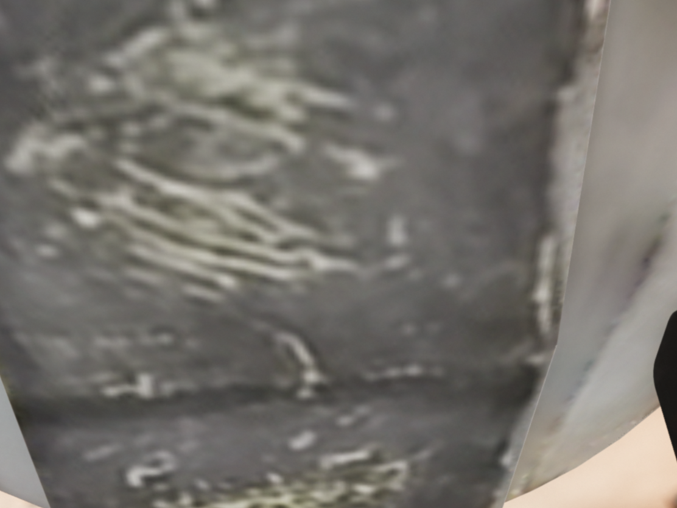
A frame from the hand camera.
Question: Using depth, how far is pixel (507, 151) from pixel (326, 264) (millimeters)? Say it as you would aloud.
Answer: twenty-three millimetres

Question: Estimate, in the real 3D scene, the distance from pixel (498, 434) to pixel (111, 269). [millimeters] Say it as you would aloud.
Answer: fifty-five millimetres

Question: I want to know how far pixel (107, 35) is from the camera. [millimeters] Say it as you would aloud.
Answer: seventy-four millimetres

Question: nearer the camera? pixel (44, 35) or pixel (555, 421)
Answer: pixel (44, 35)

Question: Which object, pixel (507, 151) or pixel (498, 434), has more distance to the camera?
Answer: pixel (498, 434)

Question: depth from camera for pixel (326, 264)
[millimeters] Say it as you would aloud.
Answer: ninety millimetres

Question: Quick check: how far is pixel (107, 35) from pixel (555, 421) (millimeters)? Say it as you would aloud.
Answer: eighty-seven millimetres

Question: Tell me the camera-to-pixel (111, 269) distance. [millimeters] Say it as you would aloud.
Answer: ninety millimetres

